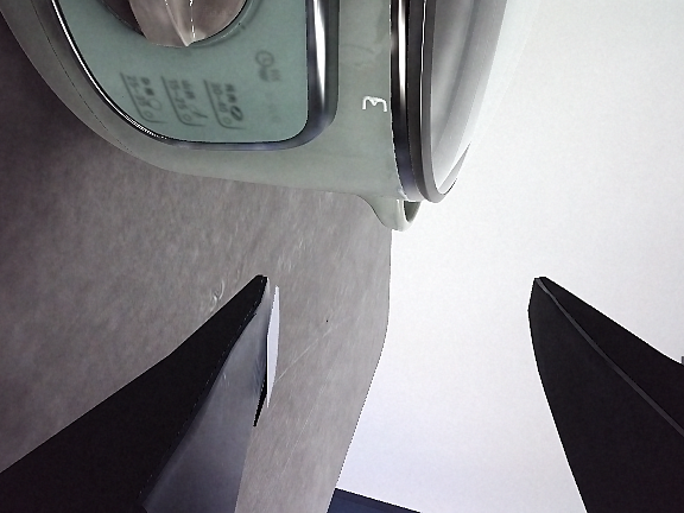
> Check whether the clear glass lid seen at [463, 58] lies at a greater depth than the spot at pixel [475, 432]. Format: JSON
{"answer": false}
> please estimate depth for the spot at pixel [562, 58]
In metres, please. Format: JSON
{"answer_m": 0.735}
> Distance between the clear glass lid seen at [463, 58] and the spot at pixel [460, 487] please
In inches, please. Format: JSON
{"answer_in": 57.2}
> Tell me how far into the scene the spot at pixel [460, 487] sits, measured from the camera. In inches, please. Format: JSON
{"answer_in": 58.7}
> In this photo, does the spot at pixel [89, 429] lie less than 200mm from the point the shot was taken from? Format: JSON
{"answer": true}
